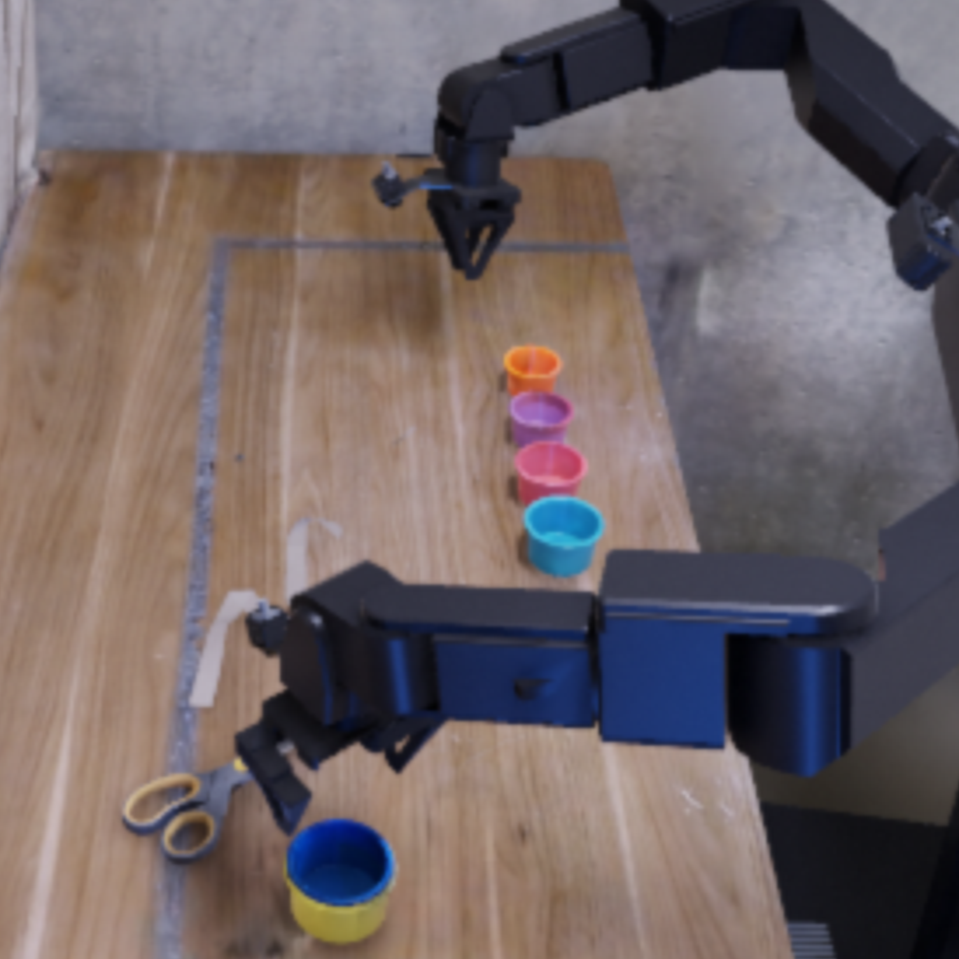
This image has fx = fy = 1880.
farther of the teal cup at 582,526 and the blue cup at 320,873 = the teal cup
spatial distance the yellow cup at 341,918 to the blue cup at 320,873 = 7 cm
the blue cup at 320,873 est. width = 8 cm
